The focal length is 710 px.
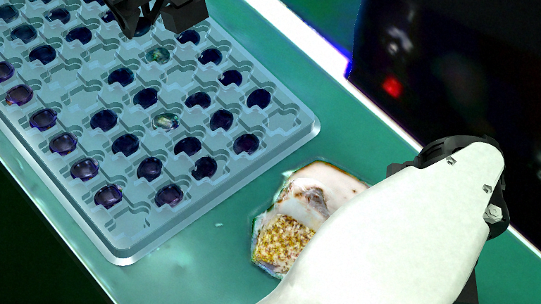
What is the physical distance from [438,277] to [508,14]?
0.300 m

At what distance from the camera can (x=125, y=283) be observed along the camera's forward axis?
693mm

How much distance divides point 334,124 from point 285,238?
16.9 centimetres

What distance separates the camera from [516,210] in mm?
753

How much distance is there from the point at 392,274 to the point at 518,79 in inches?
12.33

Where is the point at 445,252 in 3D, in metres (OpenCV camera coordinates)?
(0.108, 0.063, 0.437)

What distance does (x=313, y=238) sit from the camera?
43.7cm

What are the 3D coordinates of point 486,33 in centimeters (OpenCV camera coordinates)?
(20.0, -11.0, 65.5)

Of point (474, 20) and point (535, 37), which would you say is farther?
point (474, 20)

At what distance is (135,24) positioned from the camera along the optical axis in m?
0.804

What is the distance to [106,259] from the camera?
2.312 feet

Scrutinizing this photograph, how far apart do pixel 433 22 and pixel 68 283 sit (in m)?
1.108

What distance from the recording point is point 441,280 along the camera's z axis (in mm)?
426

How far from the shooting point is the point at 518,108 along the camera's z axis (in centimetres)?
67.4

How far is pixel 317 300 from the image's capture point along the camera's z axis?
41.4 cm

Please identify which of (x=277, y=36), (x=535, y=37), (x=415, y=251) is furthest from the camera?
(x=277, y=36)
